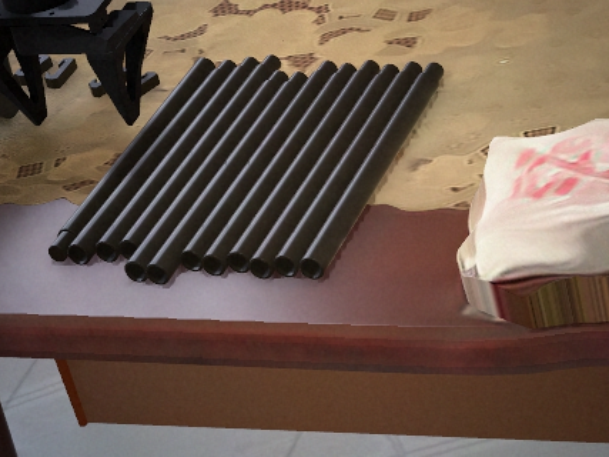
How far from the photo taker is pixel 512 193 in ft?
4.148

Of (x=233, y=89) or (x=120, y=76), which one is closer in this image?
(x=120, y=76)

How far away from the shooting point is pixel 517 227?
1235 millimetres

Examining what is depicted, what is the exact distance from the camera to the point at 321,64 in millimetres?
1527

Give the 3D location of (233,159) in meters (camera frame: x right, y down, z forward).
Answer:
(-0.049, -0.047, 1.434)

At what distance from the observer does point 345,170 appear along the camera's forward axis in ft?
4.565

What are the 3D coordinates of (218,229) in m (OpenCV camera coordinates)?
(-0.056, 0.000, 1.368)

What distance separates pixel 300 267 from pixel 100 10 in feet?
0.686

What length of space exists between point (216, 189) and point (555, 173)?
10.13 inches

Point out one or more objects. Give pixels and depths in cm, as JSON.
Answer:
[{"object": "black tube", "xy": [401, 127], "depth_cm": 142.7}]

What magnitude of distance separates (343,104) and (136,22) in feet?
0.574

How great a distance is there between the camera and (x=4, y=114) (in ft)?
5.190

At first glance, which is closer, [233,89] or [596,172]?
[596,172]

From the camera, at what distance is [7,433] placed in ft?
7.277

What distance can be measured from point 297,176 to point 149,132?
14.5 centimetres

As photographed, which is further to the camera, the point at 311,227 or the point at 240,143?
the point at 240,143

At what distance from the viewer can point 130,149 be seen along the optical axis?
147.6cm

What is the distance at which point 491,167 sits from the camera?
1.299 metres
